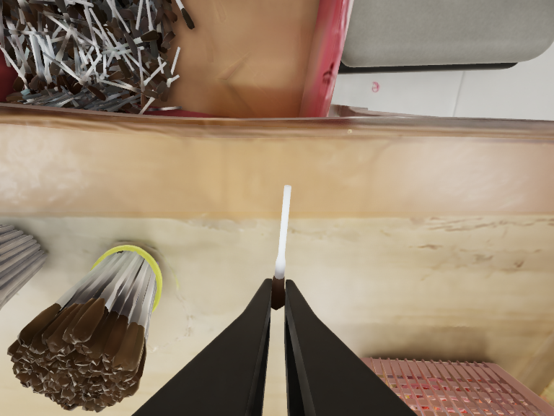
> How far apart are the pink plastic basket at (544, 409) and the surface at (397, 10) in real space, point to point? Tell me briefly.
Roughly 0.648 metres.
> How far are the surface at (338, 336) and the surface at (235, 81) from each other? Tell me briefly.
Roughly 0.265 metres.
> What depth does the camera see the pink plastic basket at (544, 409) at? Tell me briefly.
0.147 metres from the camera.
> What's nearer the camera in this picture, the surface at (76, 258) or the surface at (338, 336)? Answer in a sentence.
The surface at (76, 258) is nearer the lens.
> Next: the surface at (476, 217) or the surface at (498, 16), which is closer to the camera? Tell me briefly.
The surface at (476, 217), by the look of it.
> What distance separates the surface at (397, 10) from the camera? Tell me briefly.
Looks like 0.492 metres.
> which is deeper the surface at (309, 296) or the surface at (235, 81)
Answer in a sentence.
It's the surface at (235, 81).
